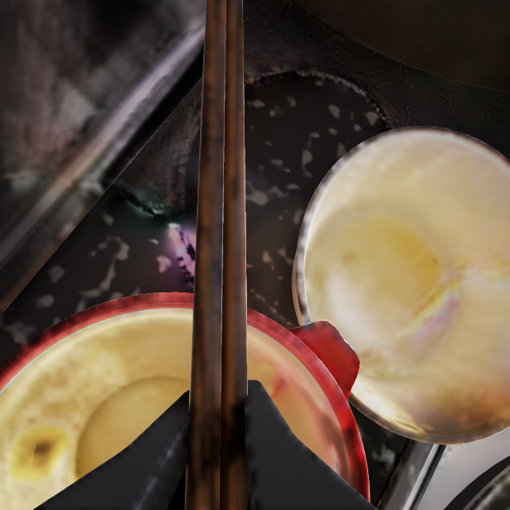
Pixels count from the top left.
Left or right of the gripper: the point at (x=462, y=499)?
Right.
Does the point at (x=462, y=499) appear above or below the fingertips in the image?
Below.
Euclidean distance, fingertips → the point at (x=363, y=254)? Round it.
0.14m.
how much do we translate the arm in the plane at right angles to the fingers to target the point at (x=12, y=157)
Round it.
Left 0.10m, up 0.04m.
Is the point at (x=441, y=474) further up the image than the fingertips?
No.
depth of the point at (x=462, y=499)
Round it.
0.26m.
